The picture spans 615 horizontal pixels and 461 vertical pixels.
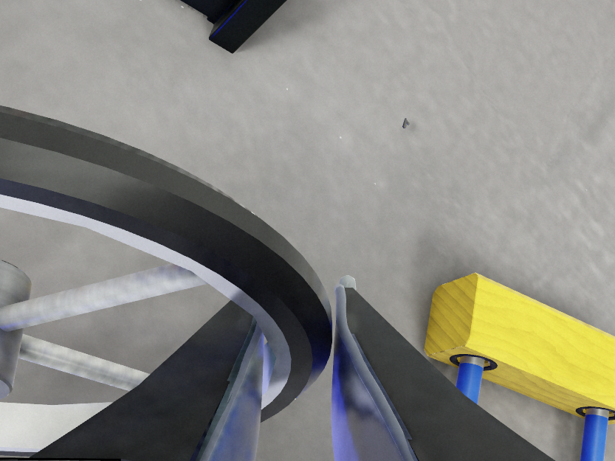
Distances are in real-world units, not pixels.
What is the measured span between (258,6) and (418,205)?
0.094 metres

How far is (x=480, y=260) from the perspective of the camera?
32.9cm

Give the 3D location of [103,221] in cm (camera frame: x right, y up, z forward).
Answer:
(-2.0, 0.1, 8.9)

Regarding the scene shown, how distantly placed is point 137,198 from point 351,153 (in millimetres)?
229

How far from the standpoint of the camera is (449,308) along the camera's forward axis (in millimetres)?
300

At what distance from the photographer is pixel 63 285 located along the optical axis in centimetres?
25.0

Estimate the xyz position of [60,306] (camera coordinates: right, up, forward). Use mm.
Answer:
(-31, -10, 114)

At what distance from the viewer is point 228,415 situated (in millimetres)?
94

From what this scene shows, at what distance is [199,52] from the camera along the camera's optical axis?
294mm

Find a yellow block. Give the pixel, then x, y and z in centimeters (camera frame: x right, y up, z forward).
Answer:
(526, 346), at (7.2, -3.8, 29.5)

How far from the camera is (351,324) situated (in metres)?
0.117

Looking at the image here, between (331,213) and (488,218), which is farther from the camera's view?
(488,218)

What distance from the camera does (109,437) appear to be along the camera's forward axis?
85 mm

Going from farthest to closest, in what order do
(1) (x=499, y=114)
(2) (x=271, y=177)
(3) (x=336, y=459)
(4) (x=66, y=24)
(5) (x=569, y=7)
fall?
(5) (x=569, y=7) → (1) (x=499, y=114) → (2) (x=271, y=177) → (4) (x=66, y=24) → (3) (x=336, y=459)

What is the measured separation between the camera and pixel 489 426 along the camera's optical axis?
0.091m

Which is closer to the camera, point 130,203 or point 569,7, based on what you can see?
point 130,203

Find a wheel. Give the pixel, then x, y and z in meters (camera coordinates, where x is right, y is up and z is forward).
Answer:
[250,254], at (-0.006, -0.003, 0.098)

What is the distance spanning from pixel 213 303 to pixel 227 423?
0.586 ft

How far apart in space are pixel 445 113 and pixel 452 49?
0.030m
